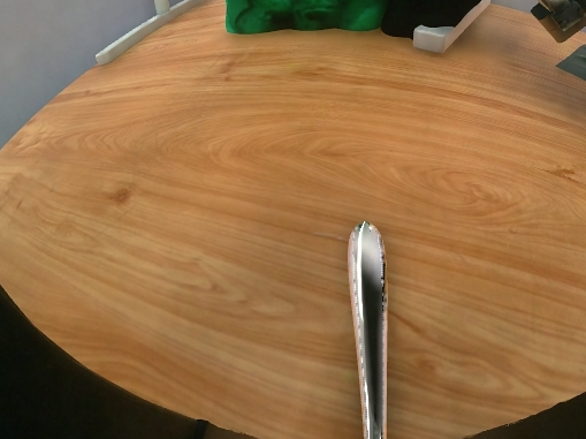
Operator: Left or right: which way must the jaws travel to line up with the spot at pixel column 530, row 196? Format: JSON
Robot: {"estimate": "right"}
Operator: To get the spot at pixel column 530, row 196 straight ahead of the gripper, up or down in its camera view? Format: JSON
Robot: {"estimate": "up"}
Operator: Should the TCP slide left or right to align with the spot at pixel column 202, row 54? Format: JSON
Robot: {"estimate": "left"}
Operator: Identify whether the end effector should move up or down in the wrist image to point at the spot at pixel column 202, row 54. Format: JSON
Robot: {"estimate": "up"}
